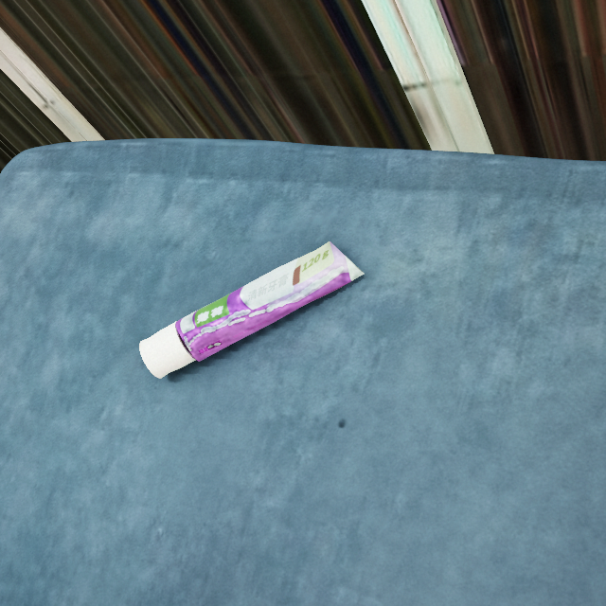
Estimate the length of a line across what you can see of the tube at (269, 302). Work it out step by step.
Real size ≈ 3.5 cm
Opposite edges: (257, 278), (278, 319)
Apparent size = √((278 − 257)² + (319 − 278)²) = 46 px
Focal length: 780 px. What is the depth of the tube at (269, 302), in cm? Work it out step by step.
Distance = focal length × real size ÷ apparent size = 780 × 3.5 ÷ 46 = 59.3 cm
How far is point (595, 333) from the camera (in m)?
0.463
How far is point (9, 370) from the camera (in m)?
0.675
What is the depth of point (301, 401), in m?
0.528
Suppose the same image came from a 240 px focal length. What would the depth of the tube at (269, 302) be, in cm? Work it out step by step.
Distance = focal length × real size ÷ apparent size = 240 × 3.5 ÷ 46 = 18.3 cm
